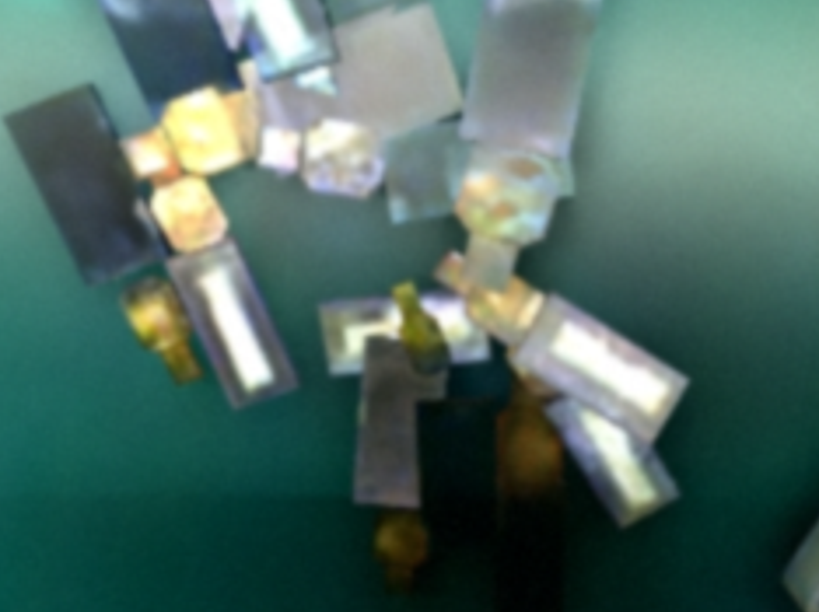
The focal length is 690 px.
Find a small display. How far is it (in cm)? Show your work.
Location: (540, 526)
Endpoints: (497, 499), (566, 501)
Size in the image = √((566 − 497)² + (501 − 499)²) = 69 px
Actual size ≈ 1.2 cm
Distance = focal length × actual size ÷ size in the image = 690 × 1.2 ÷ 69 = 12.0 cm
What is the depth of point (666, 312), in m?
0.112
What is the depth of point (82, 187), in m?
0.105
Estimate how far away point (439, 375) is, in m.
0.110
